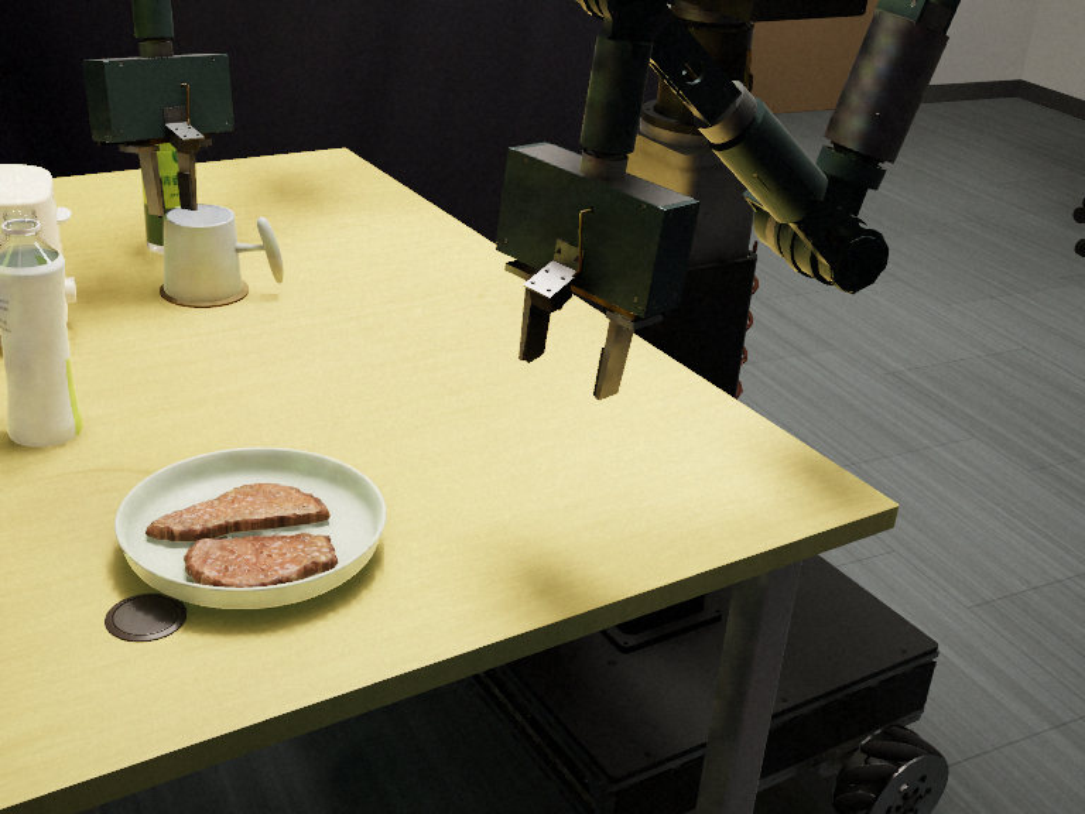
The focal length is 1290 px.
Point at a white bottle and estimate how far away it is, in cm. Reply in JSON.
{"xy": [45, 392], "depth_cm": 114.5}
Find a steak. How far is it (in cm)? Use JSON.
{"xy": [233, 516], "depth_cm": 105.4}
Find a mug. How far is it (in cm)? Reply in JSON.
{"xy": [212, 266], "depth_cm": 145.2}
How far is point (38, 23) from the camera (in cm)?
215.6
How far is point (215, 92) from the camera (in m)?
1.42
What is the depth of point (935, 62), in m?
1.09
